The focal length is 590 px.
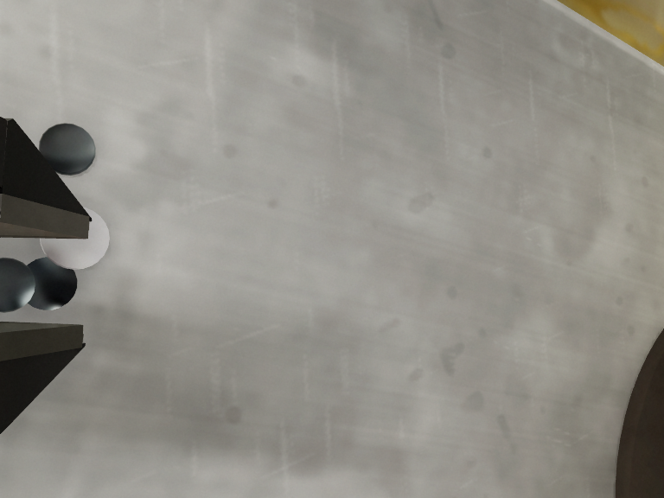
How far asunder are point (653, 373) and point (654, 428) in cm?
2.5

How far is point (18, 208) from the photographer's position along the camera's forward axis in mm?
129

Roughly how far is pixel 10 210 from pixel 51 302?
5.6cm

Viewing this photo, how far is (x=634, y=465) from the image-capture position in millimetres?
256

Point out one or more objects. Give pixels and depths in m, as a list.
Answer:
- dark disc (47,295): 0.174 m

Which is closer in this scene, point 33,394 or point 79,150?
point 33,394

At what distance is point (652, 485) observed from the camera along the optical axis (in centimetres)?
24.8

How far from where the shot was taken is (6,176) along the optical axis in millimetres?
125

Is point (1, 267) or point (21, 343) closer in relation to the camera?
point (21, 343)

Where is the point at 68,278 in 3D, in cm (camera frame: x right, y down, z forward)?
(-7.9, 0.9, 17.7)

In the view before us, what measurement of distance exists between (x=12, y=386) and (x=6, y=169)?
0.05m

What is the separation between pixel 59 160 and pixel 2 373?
0.08m

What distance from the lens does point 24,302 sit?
0.17 meters

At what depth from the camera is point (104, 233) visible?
18.1 centimetres

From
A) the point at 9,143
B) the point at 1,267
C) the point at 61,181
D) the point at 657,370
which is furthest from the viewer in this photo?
the point at 657,370

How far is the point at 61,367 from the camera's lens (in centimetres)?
14.8

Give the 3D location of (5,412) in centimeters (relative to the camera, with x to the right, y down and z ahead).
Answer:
(-7.0, 3.5, 12.7)

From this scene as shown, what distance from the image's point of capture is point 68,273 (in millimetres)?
177
